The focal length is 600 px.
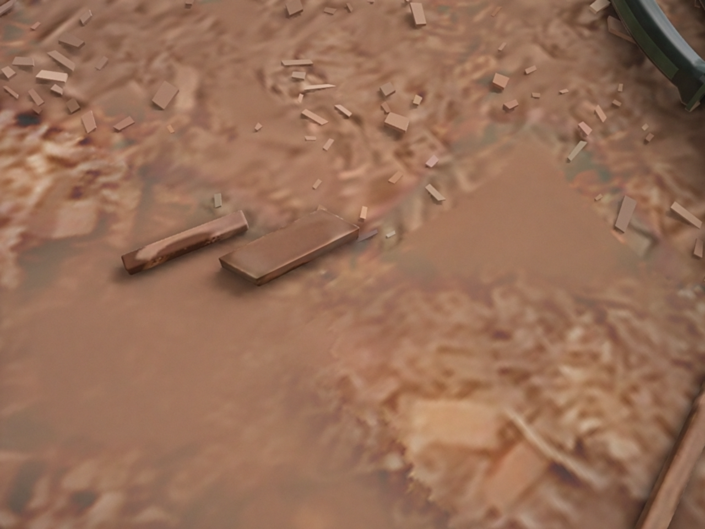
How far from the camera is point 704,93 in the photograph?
0.838 feet

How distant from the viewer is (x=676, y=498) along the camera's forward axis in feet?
0.64

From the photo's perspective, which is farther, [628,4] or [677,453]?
[628,4]

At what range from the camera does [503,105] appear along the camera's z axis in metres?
0.27

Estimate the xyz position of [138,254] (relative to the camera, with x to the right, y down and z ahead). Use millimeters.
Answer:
(-80, -4, 225)

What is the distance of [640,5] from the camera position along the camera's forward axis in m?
0.27

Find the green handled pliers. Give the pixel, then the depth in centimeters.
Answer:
(666, 48), 26.2 centimeters

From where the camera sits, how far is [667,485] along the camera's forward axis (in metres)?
0.20

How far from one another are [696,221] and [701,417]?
83 mm

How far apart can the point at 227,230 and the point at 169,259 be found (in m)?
0.02

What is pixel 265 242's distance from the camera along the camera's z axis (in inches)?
8.91

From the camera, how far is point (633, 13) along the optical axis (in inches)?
10.79

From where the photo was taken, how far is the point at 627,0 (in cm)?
27.7

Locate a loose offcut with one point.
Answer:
(305, 243)

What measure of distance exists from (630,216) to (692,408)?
0.08 m

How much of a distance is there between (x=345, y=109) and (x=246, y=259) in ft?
0.28

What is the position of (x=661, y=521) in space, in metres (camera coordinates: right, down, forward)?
(0.100, 0.083, 0.193)

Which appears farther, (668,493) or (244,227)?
(244,227)

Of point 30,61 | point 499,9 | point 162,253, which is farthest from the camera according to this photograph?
point 499,9
